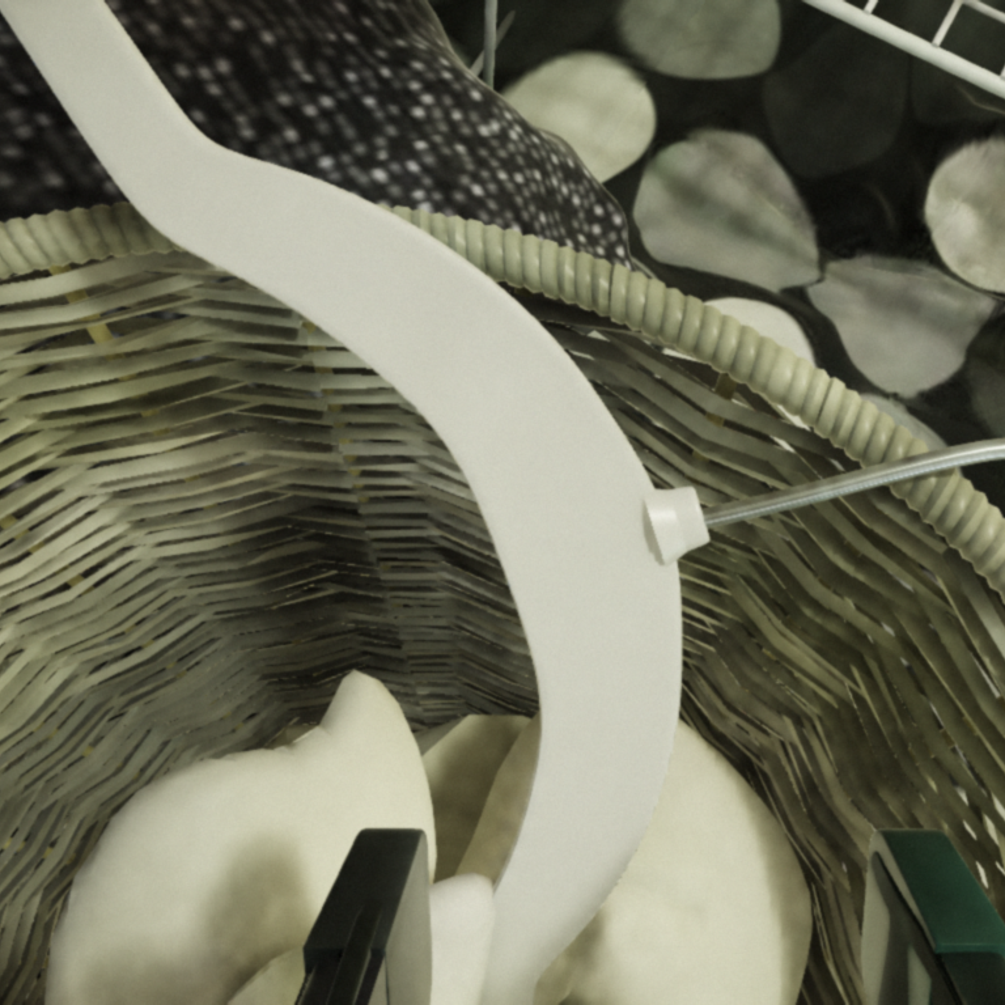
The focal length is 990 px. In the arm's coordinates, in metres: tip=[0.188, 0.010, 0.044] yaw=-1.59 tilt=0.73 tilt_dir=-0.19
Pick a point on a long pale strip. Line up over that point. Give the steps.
Long pale strip: pixel (607, 518)
Where the gripper would land: (587, 907)
Gap right in the picture: about -0.003 m
Gap up in the picture: about 0.047 m
Picture right, in the arm's axes = (cos(yaw), sin(yaw)) = (cos(-1.59), sin(-1.59)) = (-0.019, -1.000)
Picture up, in the arm's axes = (-sin(yaw), cos(yaw)) = (1.000, -0.019)
Move = gap right * picture right + gap up * picture up = -0.003 * (-0.019, -1.000) + 0.047 * (1.000, -0.019) = (0.047, 0.002) m
New position = tip + move = (0.188, 0.010) + (0.047, 0.002) = (0.235, 0.012) m
Length of the move = sqrt(0.047^2 + 0.002^2) = 0.047 m
Lined up before moving (within 0.02 m)? 0.047 >= 0.02, so no
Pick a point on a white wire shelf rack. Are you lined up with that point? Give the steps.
White wire shelf rack: pixel (999, 85)
Where the gripper would land: (587, 907)
Gap right in the picture: about 0.155 m
Gap up in the picture: about 0.275 m
Picture right, in the arm's axes = (cos(yaw), sin(yaw)) = (cos(-1.59), sin(-1.59)) = (-0.019, -1.000)
Picture up, in the arm's axes = (-sin(yaw), cos(yaw)) = (1.000, -0.019)
Move = gap right * picture right + gap up * picture up = 0.155 * (-0.019, -1.000) + 0.275 * (1.000, -0.019) = (0.272, -0.160) m
New position = tip + move = (0.188, 0.010) + (0.272, -0.160) = (0.460, -0.150) m
Length of the move = sqrt(0.272^2 + (-0.160)^2) = 0.316 m
Lined up (within 0.02 m)? 0.316 >= 0.02, so no
